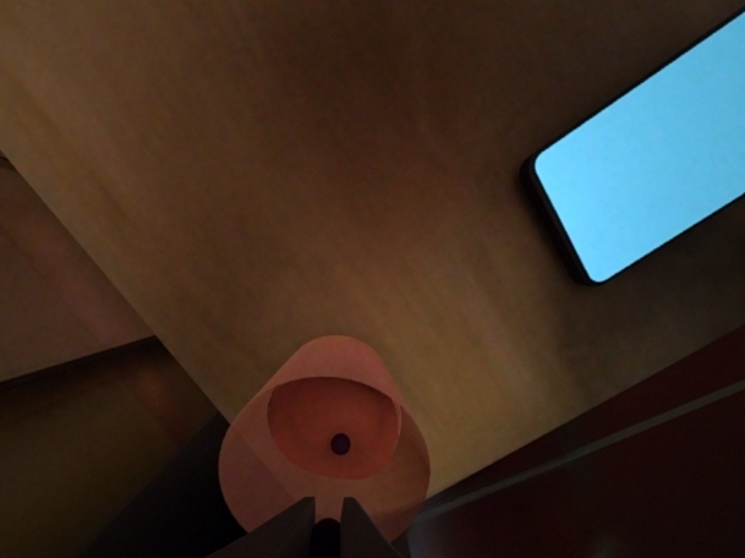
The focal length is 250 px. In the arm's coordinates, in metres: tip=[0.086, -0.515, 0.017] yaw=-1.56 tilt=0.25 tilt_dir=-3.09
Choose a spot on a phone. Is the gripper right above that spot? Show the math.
Phone: pixel (684, 162)
Where the gripper would land: (338, 414)
Offset right in the image ≈ 0.159 m
Offset up in the image ≈ 0.114 m
Image right, in the arm's axes = (cos(yaw), sin(yaw)) = (cos(-1.56), sin(-1.56)) = (0.011, -1.000)
Image up, in the arm's axes = (-sin(yaw), cos(yaw)) = (1.000, 0.011)
Move = offset right * image right + offset up * image up = 0.159 * (0.011, -1.000) + 0.114 * (1.000, 0.011) = (0.116, -0.158) m
New position = tip + move = (0.086, -0.515) + (0.116, -0.158) = (0.202, -0.673) m
Distance to move = sqrt(0.116^2 + (-0.158)^2) = 0.196 m
Lined up (within 0.02 m)? 0.196 >= 0.02, so no
